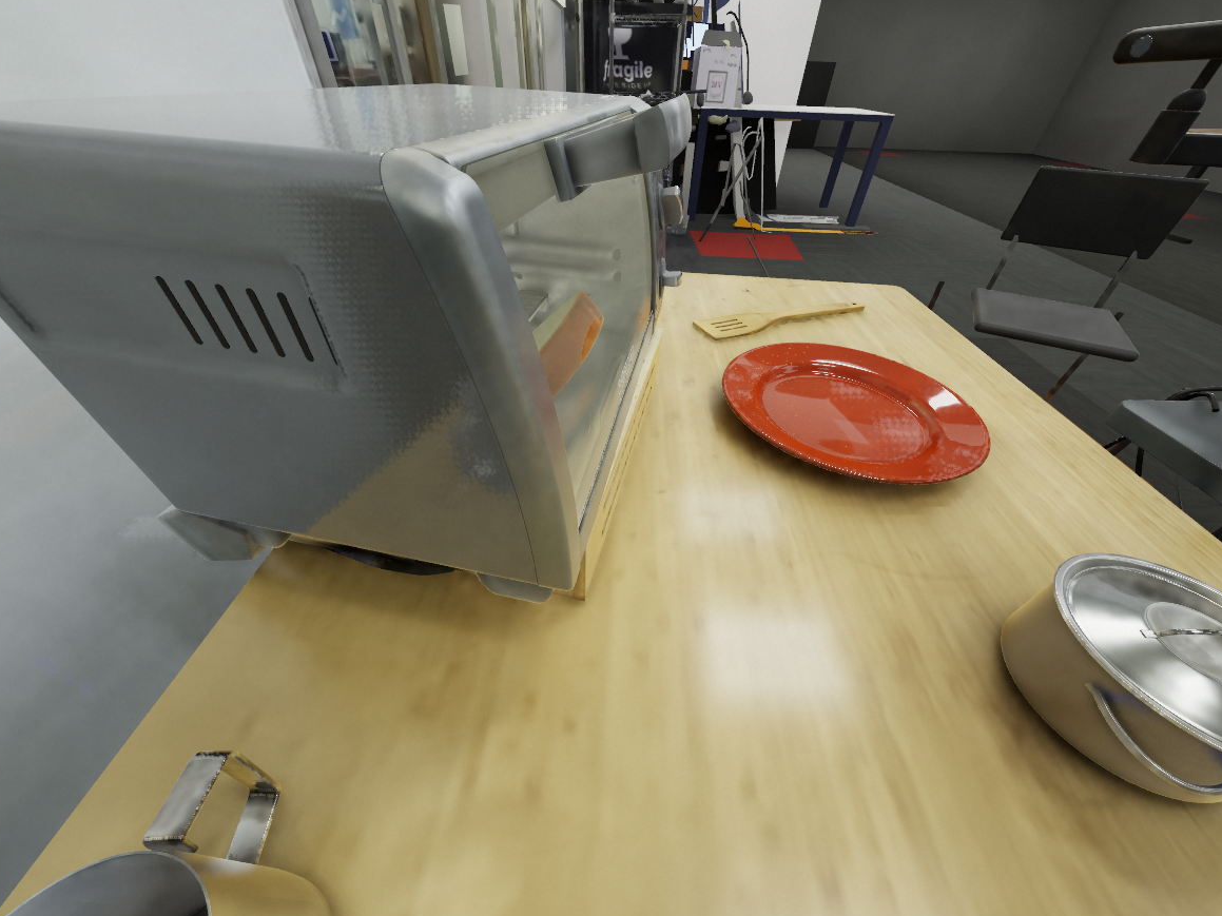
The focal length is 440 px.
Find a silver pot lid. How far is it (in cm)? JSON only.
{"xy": [1116, 603], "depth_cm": 24.3}
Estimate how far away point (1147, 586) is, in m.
0.25
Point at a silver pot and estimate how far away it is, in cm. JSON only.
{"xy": [1082, 716], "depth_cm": 23.3}
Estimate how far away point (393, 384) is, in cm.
15.2
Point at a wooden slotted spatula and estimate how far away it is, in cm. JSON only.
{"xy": [732, 325], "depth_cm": 63.3}
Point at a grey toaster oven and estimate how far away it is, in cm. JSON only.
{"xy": [371, 225], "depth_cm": 11.7}
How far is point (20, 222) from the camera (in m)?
0.14
